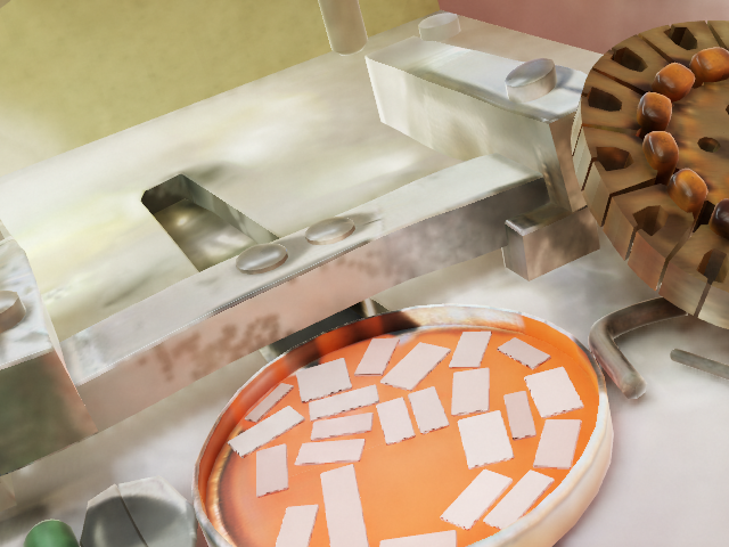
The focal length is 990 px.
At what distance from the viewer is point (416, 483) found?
240 millimetres

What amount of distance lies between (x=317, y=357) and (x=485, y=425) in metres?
0.069

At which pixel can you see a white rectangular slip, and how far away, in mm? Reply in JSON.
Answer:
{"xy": [555, 441], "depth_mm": 237}

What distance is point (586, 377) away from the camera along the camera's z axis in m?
0.259

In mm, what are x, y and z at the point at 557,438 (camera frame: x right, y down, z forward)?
(47, 40, 238)

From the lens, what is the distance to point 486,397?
0.850ft

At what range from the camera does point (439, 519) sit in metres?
0.227

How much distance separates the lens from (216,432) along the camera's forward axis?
0.271 metres

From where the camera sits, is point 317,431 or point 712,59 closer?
point 317,431

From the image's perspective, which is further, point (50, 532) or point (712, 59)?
point (712, 59)

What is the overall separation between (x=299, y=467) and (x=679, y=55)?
0.168 metres

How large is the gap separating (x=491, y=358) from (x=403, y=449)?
4.1cm

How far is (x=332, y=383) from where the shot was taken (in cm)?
28.3

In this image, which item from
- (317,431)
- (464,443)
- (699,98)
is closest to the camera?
(464,443)

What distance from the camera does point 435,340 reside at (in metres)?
0.293

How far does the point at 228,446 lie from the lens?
273 millimetres

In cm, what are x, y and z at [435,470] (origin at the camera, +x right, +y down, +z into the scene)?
(1.7, 4.8, 24.2)

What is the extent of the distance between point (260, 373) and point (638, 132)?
12.7cm
